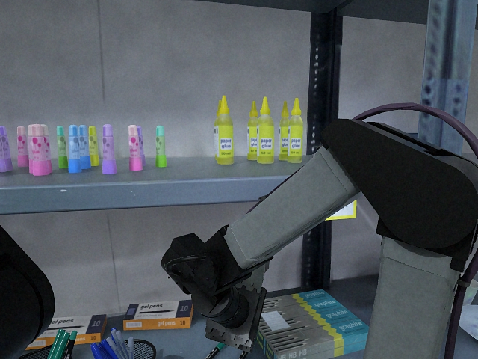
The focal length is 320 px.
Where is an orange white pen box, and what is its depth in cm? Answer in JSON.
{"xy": [156, 312], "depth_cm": 76.3}
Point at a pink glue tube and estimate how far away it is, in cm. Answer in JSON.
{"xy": [42, 164], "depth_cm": 45.8}
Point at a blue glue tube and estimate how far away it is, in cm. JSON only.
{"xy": [73, 159], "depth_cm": 48.6}
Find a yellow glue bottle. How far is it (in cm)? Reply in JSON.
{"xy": [223, 152], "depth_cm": 60.5}
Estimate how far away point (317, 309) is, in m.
0.748
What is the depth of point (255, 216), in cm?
35.5
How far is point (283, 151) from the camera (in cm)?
69.8
